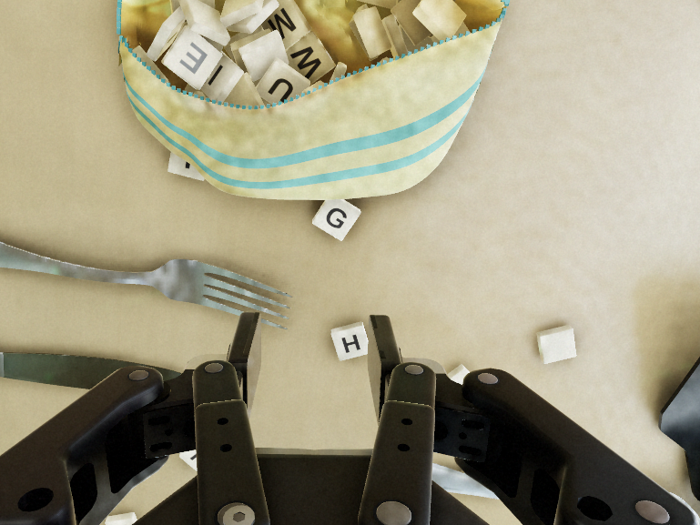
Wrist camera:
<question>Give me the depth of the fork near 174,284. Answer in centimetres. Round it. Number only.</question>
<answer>28</answer>
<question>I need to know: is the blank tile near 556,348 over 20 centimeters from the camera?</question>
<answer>yes</answer>
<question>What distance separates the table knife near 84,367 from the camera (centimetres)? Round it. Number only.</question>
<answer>30</answer>
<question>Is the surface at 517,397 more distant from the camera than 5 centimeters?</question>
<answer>yes</answer>
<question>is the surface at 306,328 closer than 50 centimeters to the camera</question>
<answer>yes</answer>
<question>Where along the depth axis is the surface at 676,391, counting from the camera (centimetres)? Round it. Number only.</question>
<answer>30</answer>
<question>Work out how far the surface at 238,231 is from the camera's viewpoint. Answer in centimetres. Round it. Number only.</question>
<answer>28</answer>
